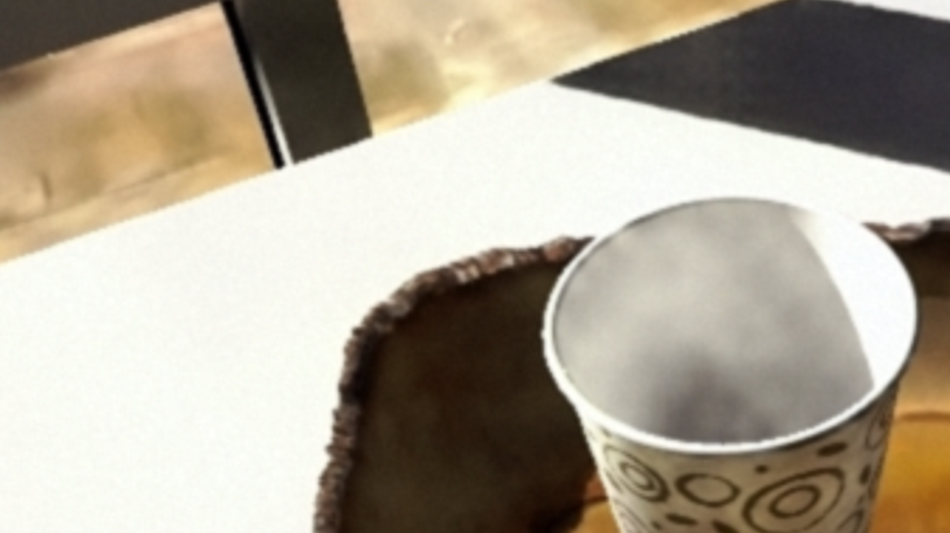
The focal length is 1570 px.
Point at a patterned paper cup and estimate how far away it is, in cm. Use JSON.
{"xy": [745, 331], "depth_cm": 42.5}
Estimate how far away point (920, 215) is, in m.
0.583
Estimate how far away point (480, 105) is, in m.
0.665
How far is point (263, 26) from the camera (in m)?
0.746
